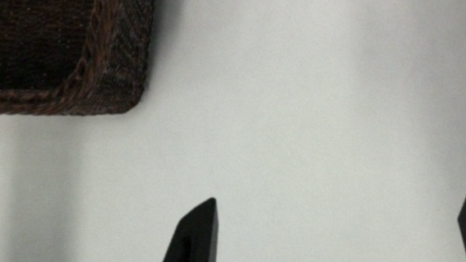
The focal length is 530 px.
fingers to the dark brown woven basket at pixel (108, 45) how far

Distance is 250 mm.

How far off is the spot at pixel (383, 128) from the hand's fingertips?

249 mm away.

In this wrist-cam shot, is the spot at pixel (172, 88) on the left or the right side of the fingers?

Hmm, left.

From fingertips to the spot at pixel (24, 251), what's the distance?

It's 390 mm.

